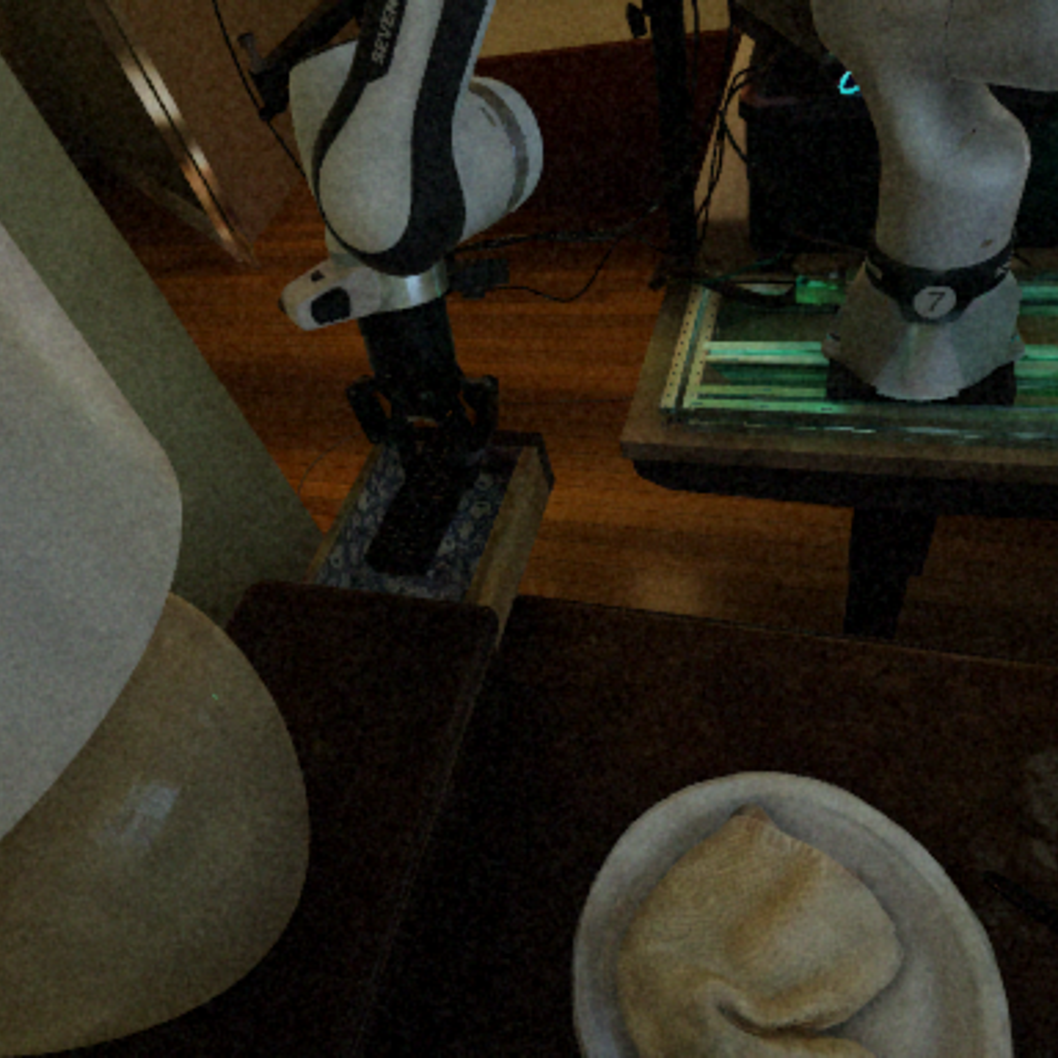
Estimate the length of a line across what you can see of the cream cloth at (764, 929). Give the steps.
Actual size: about 17.0 cm
Edges: (628, 929), (894, 929)
Size in the image = 894 - 628 = 266 px
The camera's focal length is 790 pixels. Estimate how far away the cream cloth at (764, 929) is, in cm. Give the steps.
Distance = focal length * actual size / size in the image = 790 * 17.0 / 266 = 50.5 cm
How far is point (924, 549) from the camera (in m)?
0.932
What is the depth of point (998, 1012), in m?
0.457
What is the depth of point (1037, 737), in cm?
58.8
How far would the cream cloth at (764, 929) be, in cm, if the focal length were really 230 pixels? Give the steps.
Distance = focal length * actual size / size in the image = 230 * 17.0 / 266 = 14.7 cm
